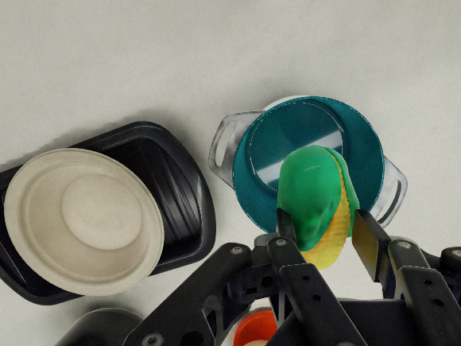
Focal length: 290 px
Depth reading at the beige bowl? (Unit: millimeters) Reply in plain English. 312 mm or so.
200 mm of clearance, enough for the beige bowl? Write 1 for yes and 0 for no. 1
